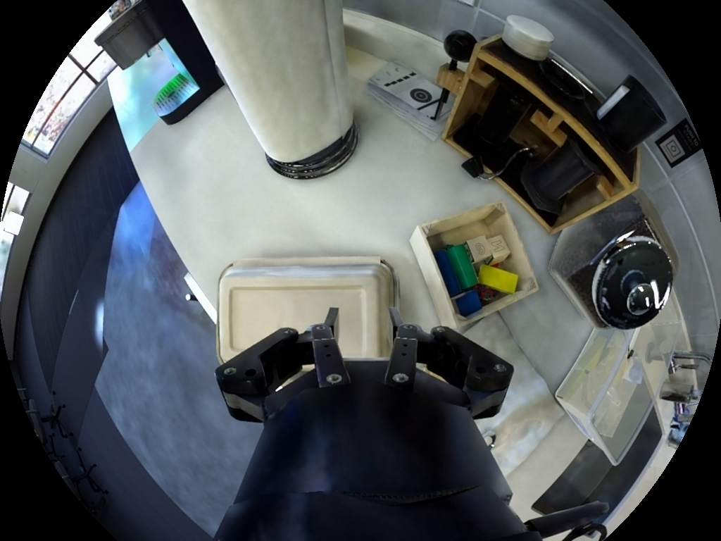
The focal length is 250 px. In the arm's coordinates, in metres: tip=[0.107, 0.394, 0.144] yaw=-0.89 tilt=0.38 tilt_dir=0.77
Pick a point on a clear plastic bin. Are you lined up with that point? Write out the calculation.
Clear plastic bin: at (591, 370)
Going straight down, the gripper lands at: (365, 316)
Offset right in the picture ≈ 0.353 m
Offset up in the picture ≈ -0.108 m
Picture right, in the arm's axes = (cos(yaw), sin(yaw)) = (cos(-0.89), sin(-0.89)) = (0.629, -0.777)
Picture up, in the arm's axes = (-sin(yaw), cos(yaw)) = (0.777, 0.629)
Move = offset right · picture right + offset up · picture up = 0.353 · (0.629, -0.777) + (-0.108) · (0.777, 0.629) = (0.138, -0.342) m
New position = tip + move = (0.107, 0.394) + (0.138, -0.342) = (0.245, 0.052) m
Distance to move = √(0.138² + (-0.342)²) = 0.369 m
Lined up (within 0.02 m)? 0.369 ≥ 0.02, so no
